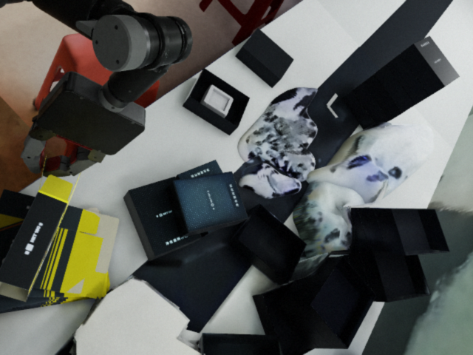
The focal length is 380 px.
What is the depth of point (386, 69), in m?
1.309
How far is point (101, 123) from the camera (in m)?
0.622
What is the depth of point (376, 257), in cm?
104.5
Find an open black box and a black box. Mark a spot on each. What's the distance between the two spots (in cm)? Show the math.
Open black box: at (264, 243), depth ≈ 107.1 cm
Black box: at (198, 202), depth ≈ 90.8 cm
Gap in the image plane ≈ 22.0 cm
Depth gap = 107.1 − 90.8 = 16.3 cm
Straight-line distance = √(gap in the image plane² + depth gap²) = √(22.0² + 16.3²) = 27.4 cm
